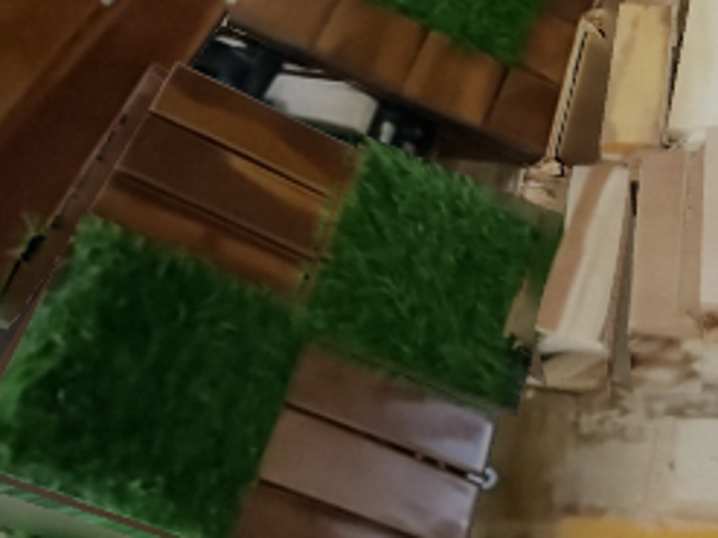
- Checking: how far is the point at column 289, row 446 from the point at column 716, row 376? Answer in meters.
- About 0.290 meters
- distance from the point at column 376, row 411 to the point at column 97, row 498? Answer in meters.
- About 0.171 meters
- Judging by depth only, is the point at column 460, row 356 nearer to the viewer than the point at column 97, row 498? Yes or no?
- No
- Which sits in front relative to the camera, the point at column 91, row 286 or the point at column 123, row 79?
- The point at column 91, row 286
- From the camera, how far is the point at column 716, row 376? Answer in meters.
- About 0.692 meters
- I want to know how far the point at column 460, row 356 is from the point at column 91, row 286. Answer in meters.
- About 0.230 meters
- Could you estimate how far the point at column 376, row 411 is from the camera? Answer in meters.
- About 0.679 meters
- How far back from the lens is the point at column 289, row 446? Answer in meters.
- About 0.653 meters
